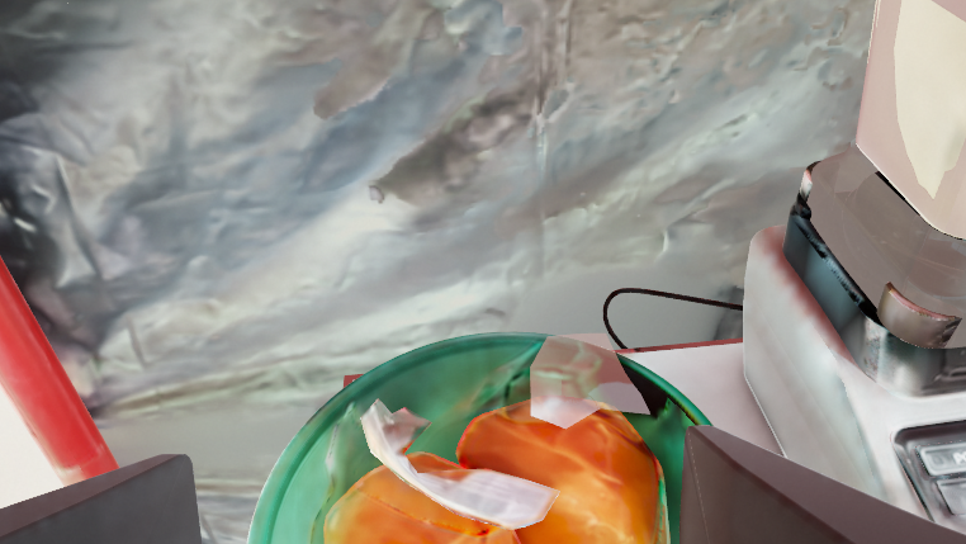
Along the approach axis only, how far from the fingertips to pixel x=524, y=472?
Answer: 13.1 inches along the approach axis.
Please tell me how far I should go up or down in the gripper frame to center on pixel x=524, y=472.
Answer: Shift 8.9 inches down.
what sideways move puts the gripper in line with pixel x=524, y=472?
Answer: It's 0.3 inches right.
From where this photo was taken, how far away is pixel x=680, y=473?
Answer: 18.3 inches.
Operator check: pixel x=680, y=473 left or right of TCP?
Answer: Looks like right.
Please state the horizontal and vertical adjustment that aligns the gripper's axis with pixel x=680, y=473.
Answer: Move the gripper 4.0 inches right and 9.1 inches down.
